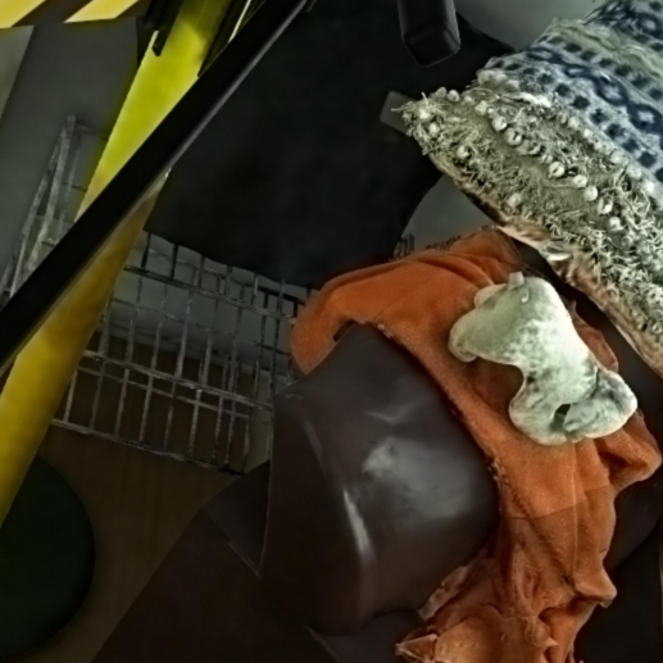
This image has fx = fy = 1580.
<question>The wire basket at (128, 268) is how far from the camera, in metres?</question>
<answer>1.94</answer>
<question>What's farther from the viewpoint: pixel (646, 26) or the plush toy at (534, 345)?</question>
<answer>pixel (646, 26)</answer>
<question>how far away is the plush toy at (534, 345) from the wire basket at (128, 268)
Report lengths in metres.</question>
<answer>0.72</answer>
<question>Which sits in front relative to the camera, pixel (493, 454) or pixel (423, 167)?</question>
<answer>pixel (493, 454)</answer>
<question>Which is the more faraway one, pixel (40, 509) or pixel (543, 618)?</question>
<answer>pixel (40, 509)</answer>
